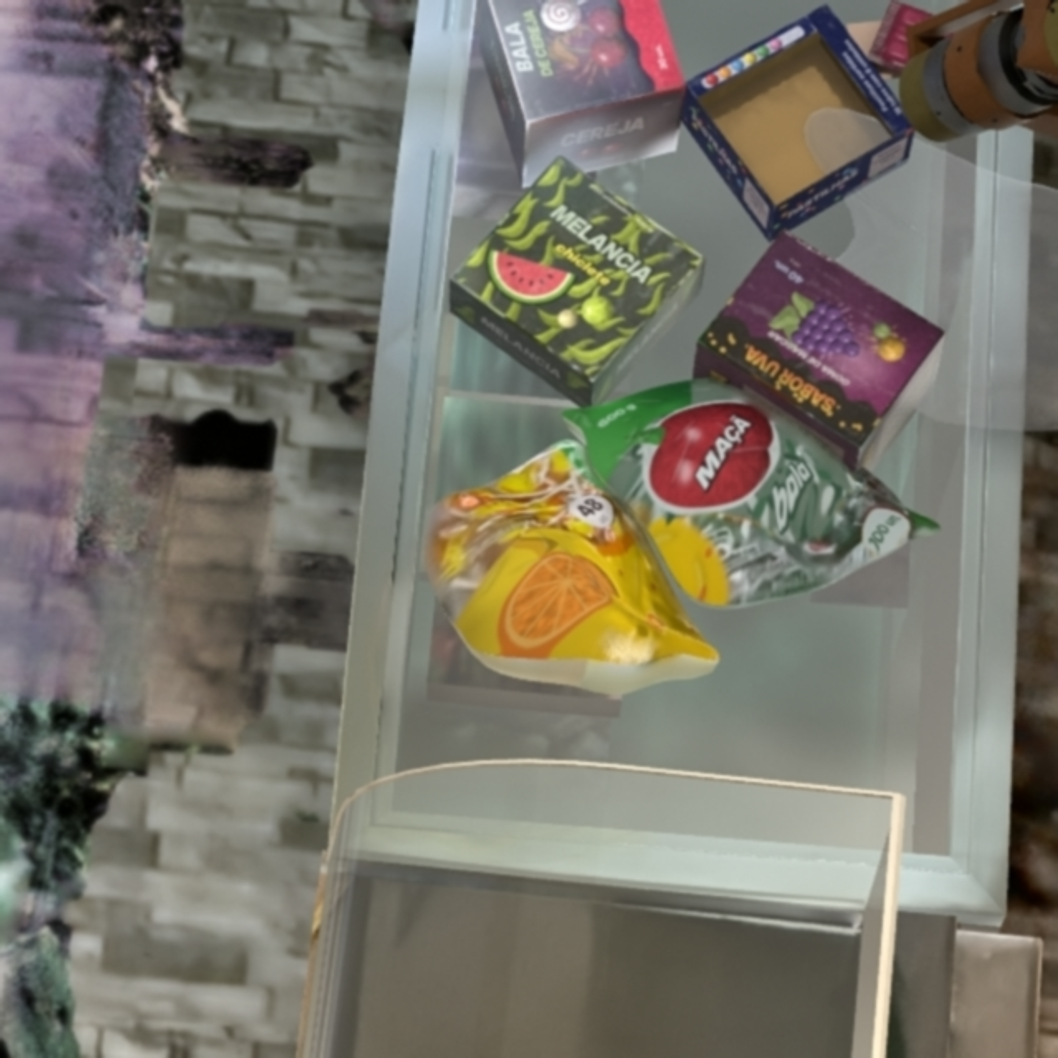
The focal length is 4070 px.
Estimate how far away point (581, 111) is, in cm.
285.7
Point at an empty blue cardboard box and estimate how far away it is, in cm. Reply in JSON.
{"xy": [784, 179], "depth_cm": 295.4}
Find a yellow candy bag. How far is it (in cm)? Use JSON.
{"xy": [513, 584], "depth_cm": 274.6}
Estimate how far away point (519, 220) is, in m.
2.874
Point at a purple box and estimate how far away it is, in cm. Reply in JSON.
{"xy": [771, 331], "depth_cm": 280.7}
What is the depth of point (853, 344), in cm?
280.6
